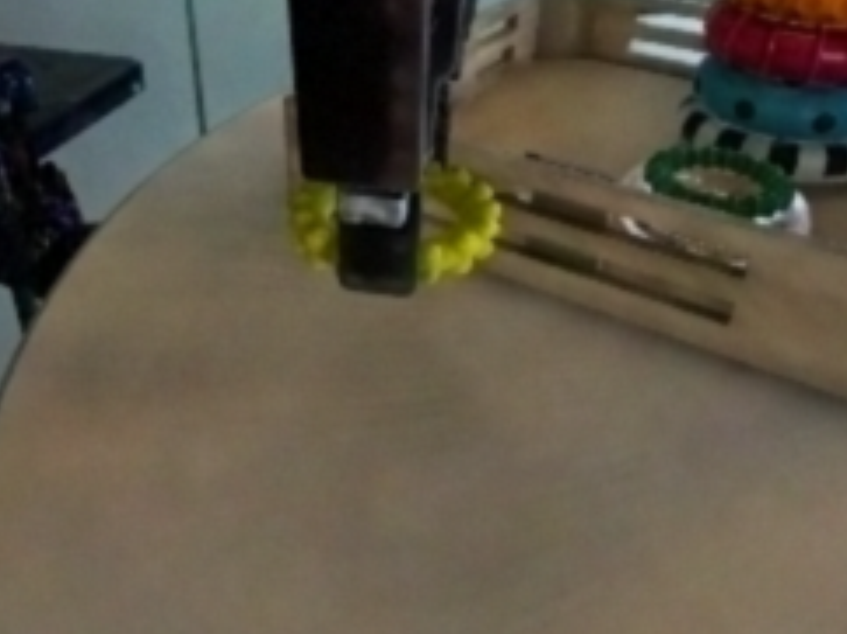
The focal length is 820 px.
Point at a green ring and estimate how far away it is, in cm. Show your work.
Location: (652, 176)
Endpoints: (651, 158), (793, 198)
Span in pixels = √((793 - 651)² + (198 - 158)²) = 148 px
Physical span ≈ 6.2 cm
Distance from the camera = focal length × physical span / span in pixels = 820 × 6.2 / 148 = 34.4 cm
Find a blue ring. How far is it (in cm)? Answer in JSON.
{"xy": [715, 89], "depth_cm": 42.3}
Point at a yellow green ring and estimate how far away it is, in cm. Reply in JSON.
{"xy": [470, 197], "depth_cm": 26.3}
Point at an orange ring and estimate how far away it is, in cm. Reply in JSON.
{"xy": [838, 5], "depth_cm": 37.4}
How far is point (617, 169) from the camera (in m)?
0.437
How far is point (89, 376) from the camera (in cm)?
29.3
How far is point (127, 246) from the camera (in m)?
0.369
